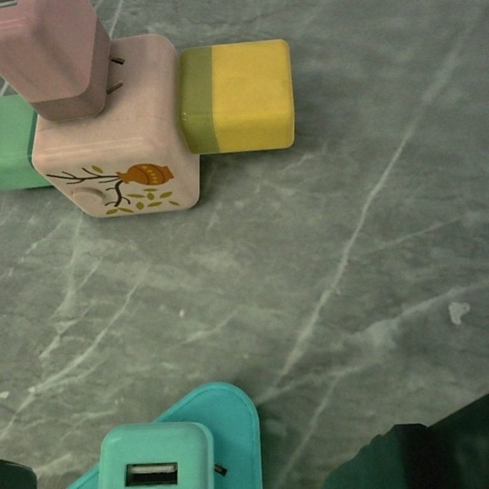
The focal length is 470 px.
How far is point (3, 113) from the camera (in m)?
0.219
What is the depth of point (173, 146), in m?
0.180
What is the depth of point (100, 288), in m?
0.218
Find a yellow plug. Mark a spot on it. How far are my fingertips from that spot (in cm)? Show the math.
Where the fingertips would meet: pixel (177, 456), depth ≈ 7.6 cm
Yellow plug: pixel (214, 83), depth ≈ 18.8 cm
Forward = object depth - fingertip depth = 18.8 - 7.6 = 11.2 cm
Right of the fingertips ≈ -0.1 cm
Down from the fingertips ≈ -10.0 cm
Straight-line distance = sqrt(forward^2 + right^2 + down^2) = sqrt(11.2^2 + (-0.1)^2 + (-10.0)^2) = 15.0 cm
